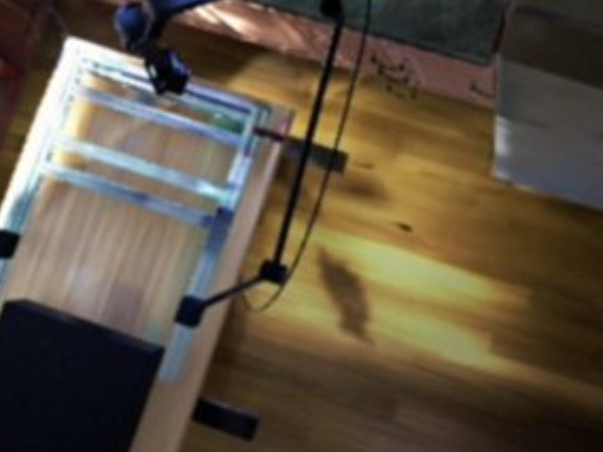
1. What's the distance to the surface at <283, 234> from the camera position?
Roughly 1.61 m from the viewpoint.
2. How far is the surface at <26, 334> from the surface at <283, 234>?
Somewhere around 0.72 m.
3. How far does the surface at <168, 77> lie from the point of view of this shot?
About 1.89 m.
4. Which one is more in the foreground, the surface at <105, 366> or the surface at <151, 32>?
The surface at <151, 32> is the nearer one.
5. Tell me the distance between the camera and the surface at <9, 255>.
Maybe 2.08 m.
